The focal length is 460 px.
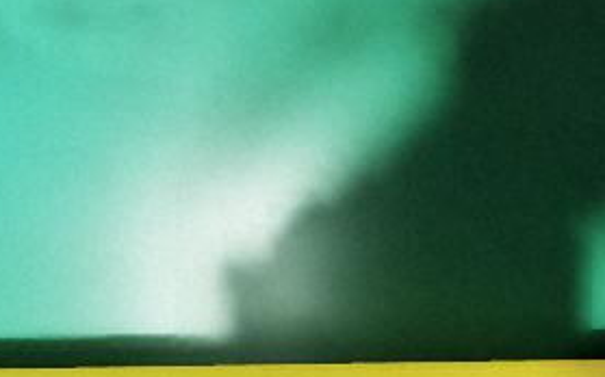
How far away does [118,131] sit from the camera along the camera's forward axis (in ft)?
0.554

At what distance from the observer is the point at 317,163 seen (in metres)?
0.162

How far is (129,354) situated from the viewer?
17.5 centimetres

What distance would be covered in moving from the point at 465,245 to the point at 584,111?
0.205 ft

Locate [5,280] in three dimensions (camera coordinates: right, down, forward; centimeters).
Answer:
(-10.2, 3.4, 17.8)

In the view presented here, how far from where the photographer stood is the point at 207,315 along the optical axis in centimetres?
17.1

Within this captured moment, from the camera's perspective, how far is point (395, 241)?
16.1 cm

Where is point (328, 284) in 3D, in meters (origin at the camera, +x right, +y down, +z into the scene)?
(0.011, 0.036, 0.165)

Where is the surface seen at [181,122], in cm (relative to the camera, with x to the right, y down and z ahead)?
(-3.9, -2.1, 16.6)

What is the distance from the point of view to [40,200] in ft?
0.571

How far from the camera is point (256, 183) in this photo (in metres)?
0.165

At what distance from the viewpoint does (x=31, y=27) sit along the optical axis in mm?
170

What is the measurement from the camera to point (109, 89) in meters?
0.168

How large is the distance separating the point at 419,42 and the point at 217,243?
0.099 m
